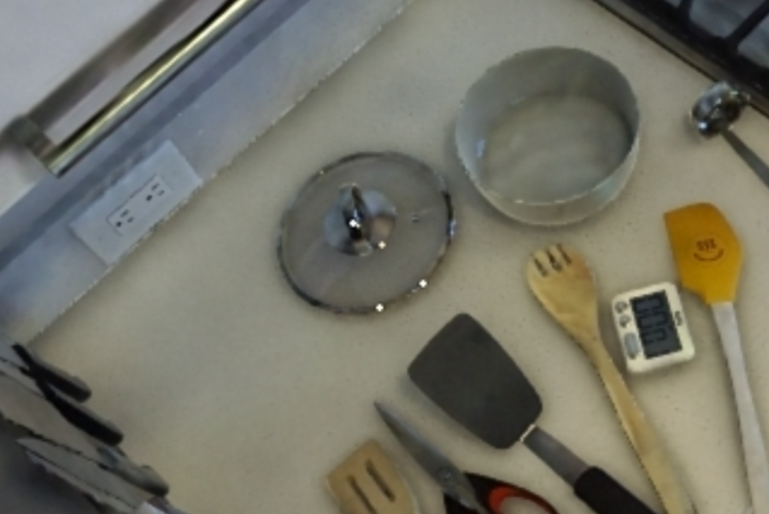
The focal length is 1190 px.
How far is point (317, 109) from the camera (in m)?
1.246
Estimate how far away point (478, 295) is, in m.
1.129
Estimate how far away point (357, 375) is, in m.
1.112
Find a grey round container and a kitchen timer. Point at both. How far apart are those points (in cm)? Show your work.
Grey round container: at (579, 119), depth ≈ 118.6 cm
Kitchen timer: at (640, 334), depth ≈ 107.0 cm
Offset in the image plane ≈ 21.8 cm
Depth offset = 118.6 - 107.0 = 11.6 cm
Total distance = √(offset in the image plane² + depth offset²) = √(21.8² + 11.6²) = 24.7 cm
